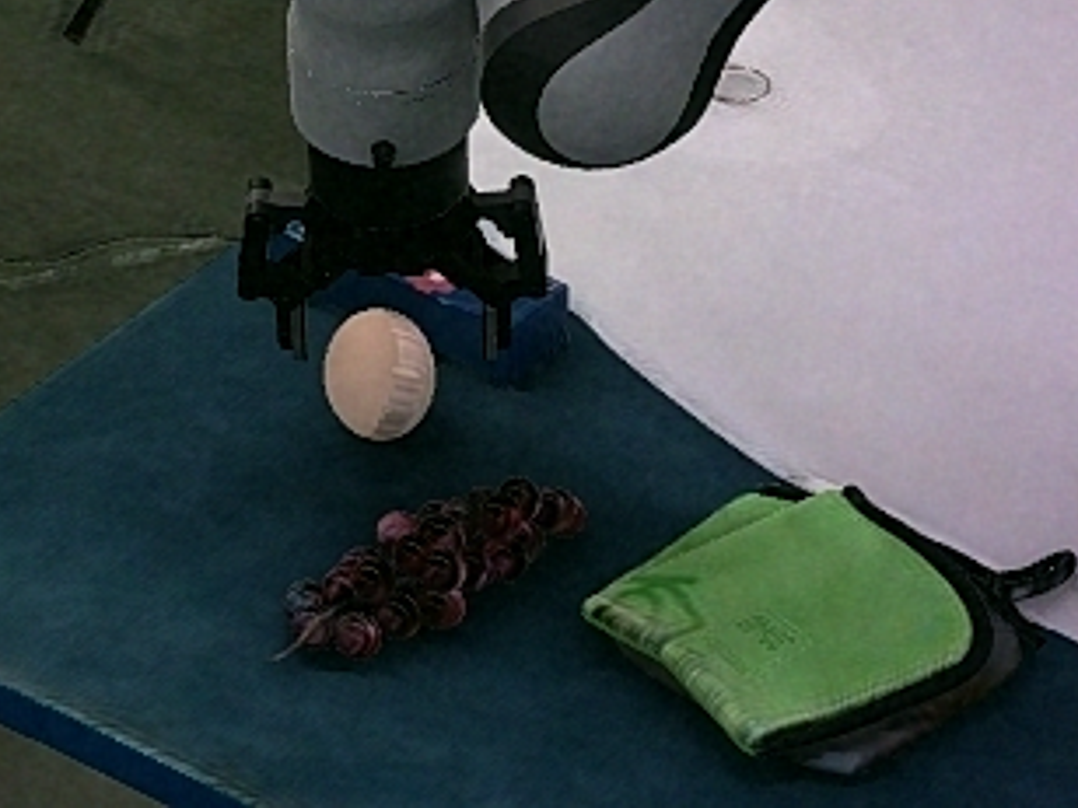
The real-world width of the beige egg near <397, 376> is close to 0.05 m.
